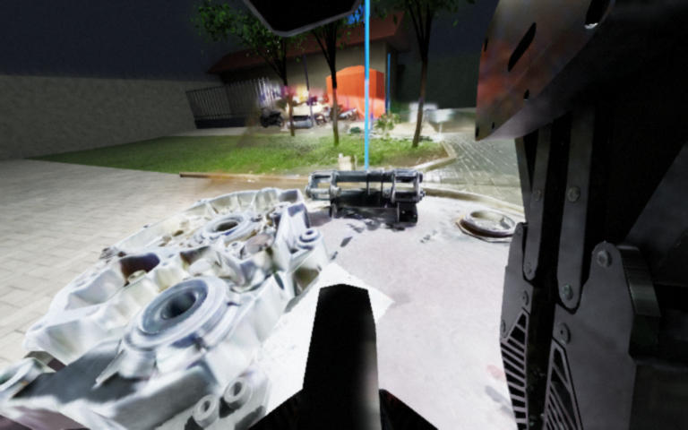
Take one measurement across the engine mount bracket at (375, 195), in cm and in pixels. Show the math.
True span ≈ 18.2 cm
Endpoints: (305, 195), (425, 195)
Span in the image = 425 - 305 = 120 px
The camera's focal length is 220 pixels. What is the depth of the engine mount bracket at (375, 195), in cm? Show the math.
Distance = focal length × true span / span in the image = 220 × 18.2 / 120 = 33.4 cm
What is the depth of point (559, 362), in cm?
6.1
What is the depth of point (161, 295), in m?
0.150
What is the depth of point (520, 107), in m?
0.058
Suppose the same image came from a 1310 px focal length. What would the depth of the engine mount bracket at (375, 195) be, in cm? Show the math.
Distance = focal length × true span / span in the image = 1310 × 18.2 / 120 = 198.7 cm
